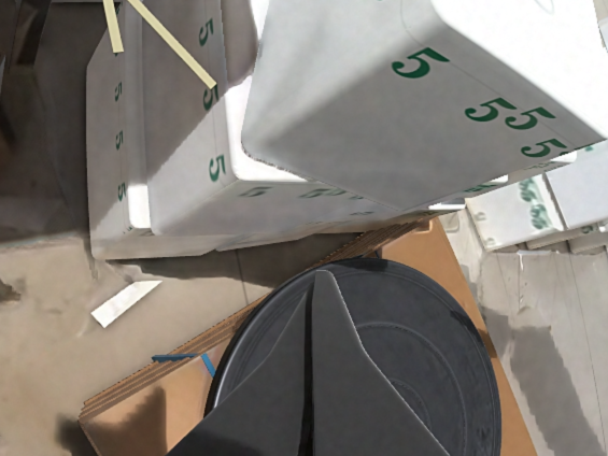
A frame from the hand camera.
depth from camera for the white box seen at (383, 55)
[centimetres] 23.1 cm
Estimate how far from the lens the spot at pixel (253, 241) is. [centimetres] 67.4 cm
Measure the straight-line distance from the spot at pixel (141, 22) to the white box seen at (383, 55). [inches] 14.7 in
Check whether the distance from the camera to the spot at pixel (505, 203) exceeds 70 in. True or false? false
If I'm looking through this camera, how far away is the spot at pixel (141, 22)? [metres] 0.517 m
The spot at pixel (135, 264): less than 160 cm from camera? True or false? true
